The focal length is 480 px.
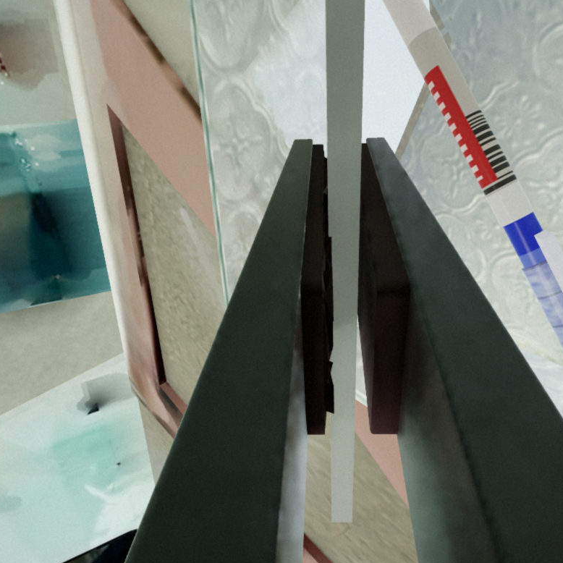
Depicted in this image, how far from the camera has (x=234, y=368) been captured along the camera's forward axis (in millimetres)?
33

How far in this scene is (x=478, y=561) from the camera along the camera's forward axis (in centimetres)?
2.4

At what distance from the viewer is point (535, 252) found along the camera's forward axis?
13.5cm

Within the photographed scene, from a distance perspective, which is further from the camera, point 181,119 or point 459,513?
point 181,119

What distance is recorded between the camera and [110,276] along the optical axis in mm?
465

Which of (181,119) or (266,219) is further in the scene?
(181,119)

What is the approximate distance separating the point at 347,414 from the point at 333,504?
23 mm

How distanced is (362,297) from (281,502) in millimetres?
40

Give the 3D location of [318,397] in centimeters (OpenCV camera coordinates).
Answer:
(0.4, 1.2, 4.9)

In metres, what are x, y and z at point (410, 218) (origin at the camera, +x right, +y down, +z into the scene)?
(0.015, -0.007, 0.055)

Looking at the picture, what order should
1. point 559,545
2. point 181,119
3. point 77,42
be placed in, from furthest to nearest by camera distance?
point 77,42 > point 181,119 > point 559,545

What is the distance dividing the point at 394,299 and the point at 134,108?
0.304m

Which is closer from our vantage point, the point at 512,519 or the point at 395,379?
the point at 512,519

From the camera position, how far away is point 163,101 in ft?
0.919

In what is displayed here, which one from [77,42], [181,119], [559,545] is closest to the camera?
[559,545]

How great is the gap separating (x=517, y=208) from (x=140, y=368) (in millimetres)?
436

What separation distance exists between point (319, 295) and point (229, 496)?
23 mm

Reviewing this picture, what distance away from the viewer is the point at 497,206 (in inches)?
5.46

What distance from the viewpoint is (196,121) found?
263mm

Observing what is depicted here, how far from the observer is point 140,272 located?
0.409 metres

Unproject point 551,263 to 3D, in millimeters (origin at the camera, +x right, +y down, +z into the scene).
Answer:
(76, -5, 132)

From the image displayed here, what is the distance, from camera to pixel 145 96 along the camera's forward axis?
0.293 meters
